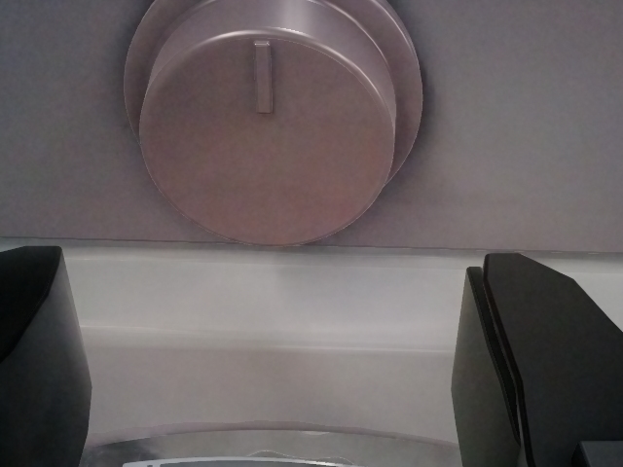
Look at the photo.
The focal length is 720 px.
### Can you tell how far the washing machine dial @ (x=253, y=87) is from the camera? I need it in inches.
4.0 inches.

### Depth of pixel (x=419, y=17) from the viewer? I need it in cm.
11.4 centimetres.

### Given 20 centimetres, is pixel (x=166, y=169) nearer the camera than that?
Yep.

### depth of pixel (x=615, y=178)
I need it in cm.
13.2 centimetres.

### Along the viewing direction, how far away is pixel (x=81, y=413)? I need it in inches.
3.4 inches.

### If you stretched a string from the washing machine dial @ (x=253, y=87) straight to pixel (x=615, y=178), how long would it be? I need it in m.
0.071 metres.

